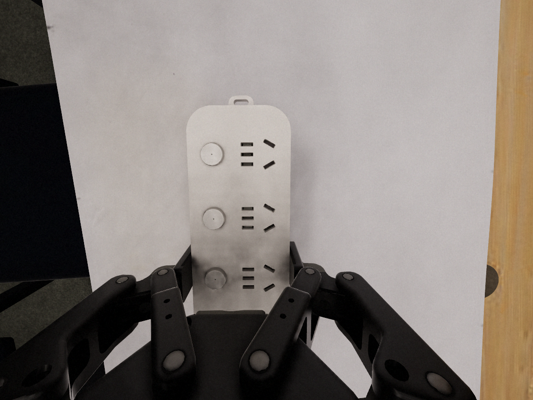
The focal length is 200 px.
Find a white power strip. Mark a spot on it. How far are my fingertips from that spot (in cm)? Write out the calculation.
Where the fingertips would meet: pixel (243, 250), depth ≈ 16.0 cm
White power strip: pixel (237, 240), depth ≈ 13.0 cm
Forward = object depth - fingertip depth = 13.0 - 16.0 = -3.0 cm
Right of the fingertips ≈ -0.2 cm
Down from the fingertips ≈ -1.8 cm
Distance = sqrt(forward^2 + right^2 + down^2) = sqrt((-3.0)^2 + (-0.2)^2 + (-1.8)^2) = 3.5 cm
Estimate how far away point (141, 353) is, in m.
0.07
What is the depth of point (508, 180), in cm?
24.8
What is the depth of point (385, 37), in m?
0.21
